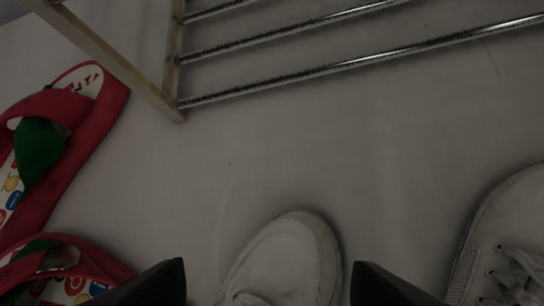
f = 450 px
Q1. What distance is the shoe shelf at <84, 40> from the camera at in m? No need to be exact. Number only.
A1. 0.36

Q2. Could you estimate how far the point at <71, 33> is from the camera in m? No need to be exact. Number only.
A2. 0.35

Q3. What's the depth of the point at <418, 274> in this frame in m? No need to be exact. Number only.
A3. 0.33

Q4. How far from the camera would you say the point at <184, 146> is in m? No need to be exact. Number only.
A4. 0.47

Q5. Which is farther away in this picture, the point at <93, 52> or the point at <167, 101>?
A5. point at <167, 101>

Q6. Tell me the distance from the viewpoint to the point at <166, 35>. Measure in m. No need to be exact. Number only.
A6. 0.55

